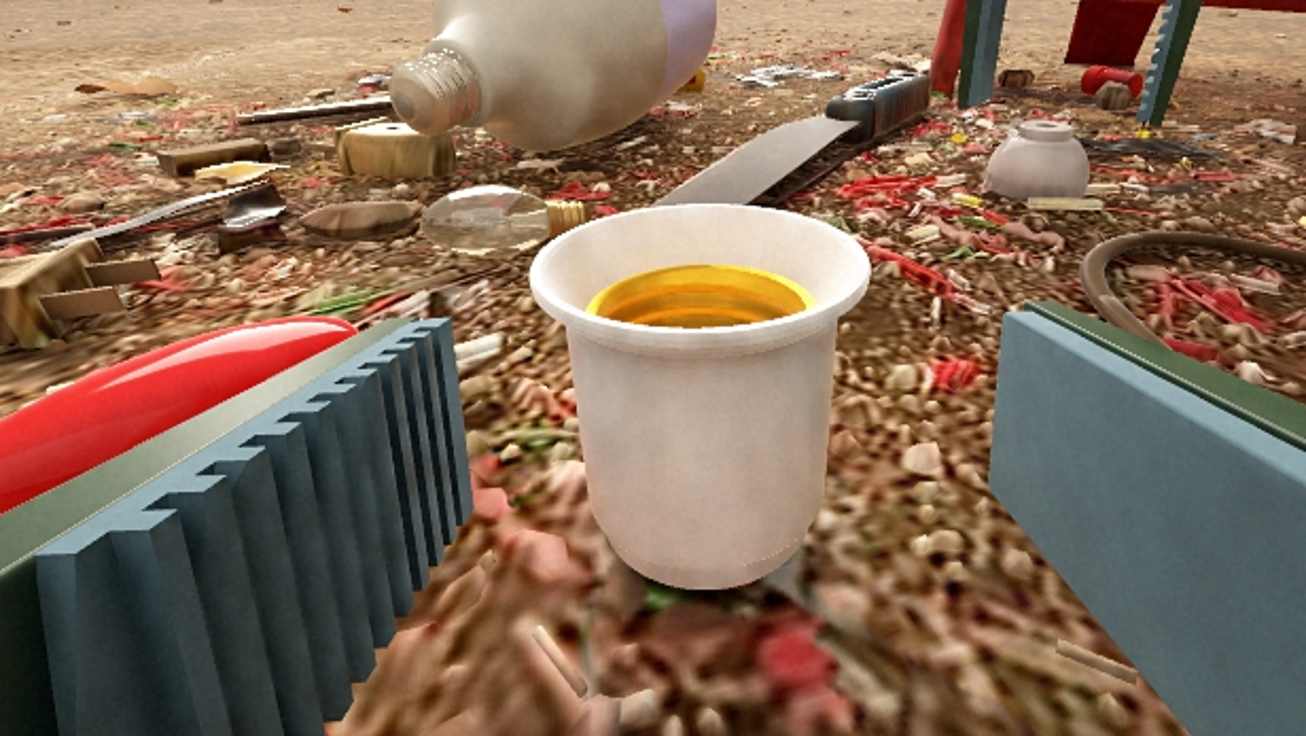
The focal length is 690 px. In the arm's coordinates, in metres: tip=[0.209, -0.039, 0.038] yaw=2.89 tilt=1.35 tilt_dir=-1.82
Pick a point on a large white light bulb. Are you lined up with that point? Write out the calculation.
Large white light bulb: at (586, 43)
Spot straight below the gripper: (727, 495)
Error right in the picture ~ -0.046 m
Error up in the picture ~ 0.223 m
Picture right, in the arm's axes = (cos(yaw), sin(yaw)) = (cos(2.89), sin(2.89)) = (-0.969, 0.249)
Picture up, in the arm's axes = (-sin(yaw), cos(yaw)) = (-0.249, -0.969)
Move = error right * picture right + error up * picture up = -0.046 * (-0.969, 0.249) + 0.223 * (-0.249, -0.969) = (-0.011, -0.228) m
New position = tip + move = (0.209, -0.039) + (-0.011, -0.228) = (0.198, -0.267) m
Distance to move = sqrt((-0.011)**2 + (-0.228)**2) = 0.228 m
Lined up (within 0.02 m)? 0.228 >= 0.02, so no
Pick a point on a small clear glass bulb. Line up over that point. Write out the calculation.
Small clear glass bulb: at (471, 217)
Spot straight below the gripper: (727, 495)
Error right in the picture ~ -0.064 m
Error up in the picture ~ 0.113 m
Picture right, in the arm's axes = (cos(yaw), sin(yaw)) = (cos(2.89), sin(2.89)) = (-0.969, 0.249)
Picture up, in the arm's axes = (-sin(yaw), cos(yaw)) = (-0.249, -0.969)
Move = error right * picture right + error up * picture up = -0.064 * (-0.969, 0.249) + 0.113 * (-0.249, -0.969) = (0.034, -0.125) m
New position = tip + move = (0.209, -0.039) + (0.034, -0.125) = (0.243, -0.164) m
Distance to move = sqrt(0.034**2 + (-0.125)**2) = 0.130 m
Lined up to begin with (within 0.02 m)? 0.130 >= 0.02, so no
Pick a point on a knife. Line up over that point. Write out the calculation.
Knife: at (753, 164)
Spot straight below the gripper: (727, 495)
Error right in the picture ~ 0.017 m
Error up in the picture ~ 0.187 m
Picture right, in the arm's axes = (cos(yaw), sin(yaw)) = (cos(2.89), sin(2.89)) = (-0.969, 0.249)
Picture up, in the arm's axes = (-sin(yaw), cos(yaw)) = (-0.249, -0.969)
Move = error right * picture right + error up * picture up = 0.017 * (-0.969, 0.249) + 0.187 * (-0.249, -0.969) = (-0.063, -0.177) m
New position = tip + move = (0.209, -0.039) + (-0.063, -0.177) = (0.146, -0.216) m
Distance to move = sqrt((-0.063)**2 + (-0.177)**2) = 0.188 m
Lined up to begin with (within 0.02 m)? 0.188 >= 0.02, so no
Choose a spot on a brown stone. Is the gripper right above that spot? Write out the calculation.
Brown stone: at (350, 215)
Spot straight below the gripper: (727, 495)
Error right in the picture ~ -0.110 m
Error up in the picture ~ 0.139 m
Picture right, in the arm's axes = (cos(yaw), sin(yaw)) = (cos(2.89), sin(2.89)) = (-0.969, 0.249)
Picture up, in the arm's axes = (-sin(yaw), cos(yaw)) = (-0.249, -0.969)
Move = error right * picture right + error up * picture up = -0.110 * (-0.969, 0.249) + 0.139 * (-0.249, -0.969) = (0.072, -0.162) m
New position = tip + move = (0.209, -0.039) + (0.072, -0.162) = (0.281, -0.201) m
Distance to move = sqrt(0.072**2 + (-0.162)**2) = 0.177 m
Lined up (within 0.02 m)? 0.177 >= 0.02, so no
